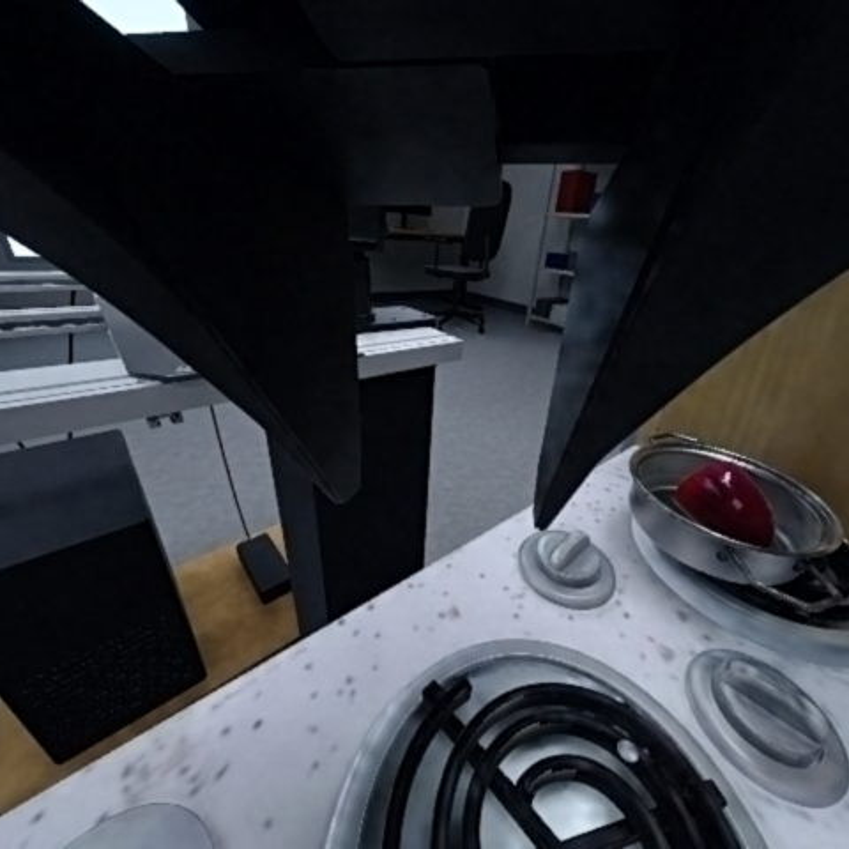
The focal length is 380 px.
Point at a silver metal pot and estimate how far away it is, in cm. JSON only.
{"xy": [795, 520], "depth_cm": 21.6}
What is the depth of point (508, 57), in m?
0.072
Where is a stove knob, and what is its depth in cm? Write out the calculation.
Position in the image: (754, 699)
Edges: (742, 737), (794, 686)
Apparent span = √((794 − 742)² + (737 − 686)²) = 73 px
Real span ≈ 2.8 cm
Depth = focal length × real span / apparent span = 380 × 2.8 / 73 = 14.6 cm
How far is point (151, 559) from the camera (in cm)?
43.7
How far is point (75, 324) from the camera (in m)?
0.358
